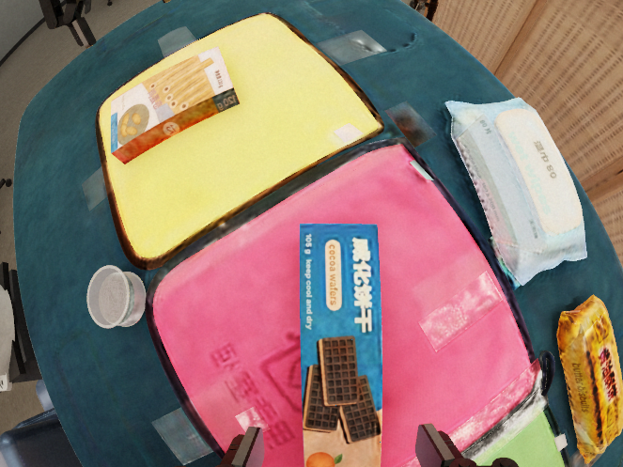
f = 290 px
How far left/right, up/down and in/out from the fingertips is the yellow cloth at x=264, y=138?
6.8 centimetres to the left, then 21.8 centimetres up, then 12.2 centimetres forward
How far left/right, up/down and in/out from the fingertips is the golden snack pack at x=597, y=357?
24.4 centimetres to the right, then 1.2 centimetres up, then 3.3 centimetres forward
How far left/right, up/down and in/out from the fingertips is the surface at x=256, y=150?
7.5 centimetres to the left, then 20.4 centimetres up, then 11.9 centimetres forward
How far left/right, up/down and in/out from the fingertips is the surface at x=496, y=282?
14.7 centimetres to the right, then 8.0 centimetres up, then 9.1 centimetres forward
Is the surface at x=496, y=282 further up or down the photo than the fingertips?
up
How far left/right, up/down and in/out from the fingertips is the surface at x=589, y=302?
25.4 centimetres to the right, then 6.0 centimetres up, then 6.1 centimetres forward
